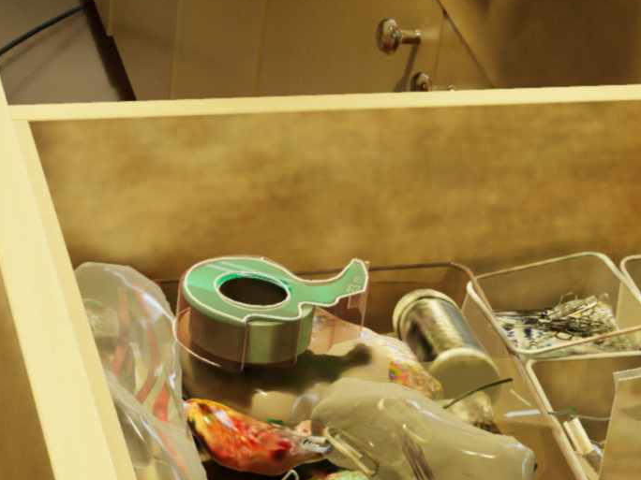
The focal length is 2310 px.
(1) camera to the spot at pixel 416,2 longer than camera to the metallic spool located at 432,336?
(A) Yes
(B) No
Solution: (A) Yes
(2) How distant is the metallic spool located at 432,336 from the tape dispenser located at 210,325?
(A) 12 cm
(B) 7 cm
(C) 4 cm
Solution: (A) 12 cm
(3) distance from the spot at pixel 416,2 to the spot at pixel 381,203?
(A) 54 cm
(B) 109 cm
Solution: (A) 54 cm
